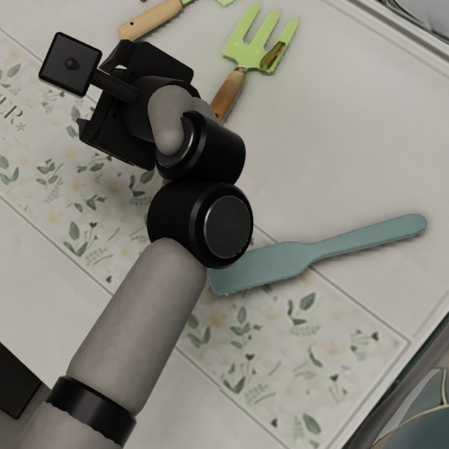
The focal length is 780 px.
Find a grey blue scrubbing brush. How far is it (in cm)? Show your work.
Pixel: (276, 261)
Endpoints: (209, 280), (426, 220)
Size in pixels = √((426 − 209)² + (280 − 220)²) = 225 px
Real size ≈ 22.6 cm
Depth = focal length × real size ÷ size in pixels = 780 × 22.6 ÷ 225 = 78.3 cm
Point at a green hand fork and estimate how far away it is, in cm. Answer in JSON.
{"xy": [247, 58], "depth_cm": 87.8}
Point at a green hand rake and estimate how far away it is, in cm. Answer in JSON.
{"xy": [166, 9], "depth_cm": 90.1}
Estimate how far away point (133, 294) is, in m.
0.547
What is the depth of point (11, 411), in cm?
130.8
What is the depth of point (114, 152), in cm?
68.8
